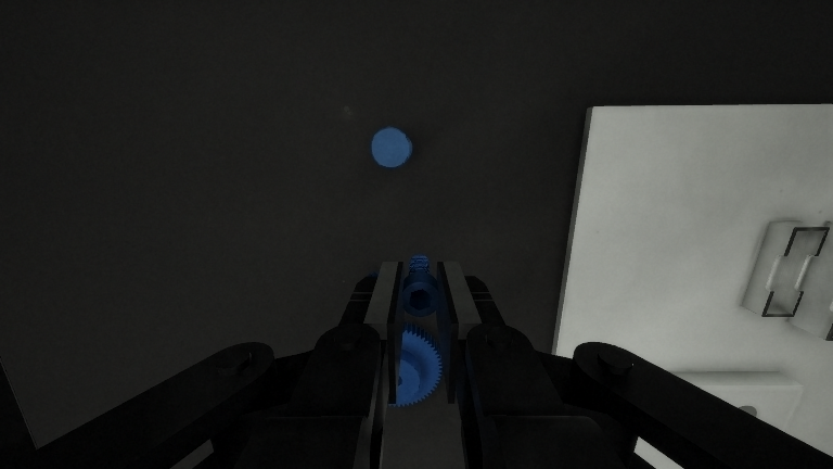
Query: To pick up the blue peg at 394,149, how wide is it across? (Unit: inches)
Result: 0.6 inches.
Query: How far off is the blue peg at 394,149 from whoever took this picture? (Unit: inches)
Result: 4.7 inches.
